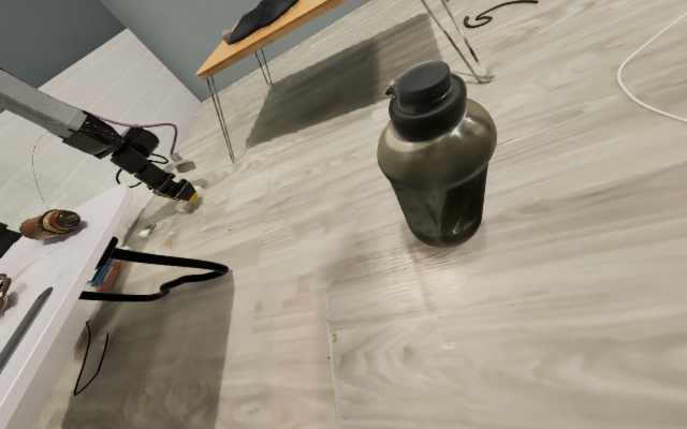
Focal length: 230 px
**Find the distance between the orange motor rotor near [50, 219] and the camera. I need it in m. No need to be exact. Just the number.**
0.27

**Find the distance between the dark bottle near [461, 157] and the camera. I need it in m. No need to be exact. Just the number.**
0.19

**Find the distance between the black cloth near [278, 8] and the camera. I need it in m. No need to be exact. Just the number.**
0.52

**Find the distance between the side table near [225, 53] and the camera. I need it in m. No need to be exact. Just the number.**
0.57

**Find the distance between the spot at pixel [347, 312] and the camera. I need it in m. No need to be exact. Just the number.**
0.35

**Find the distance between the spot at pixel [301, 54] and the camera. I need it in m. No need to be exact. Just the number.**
1.06

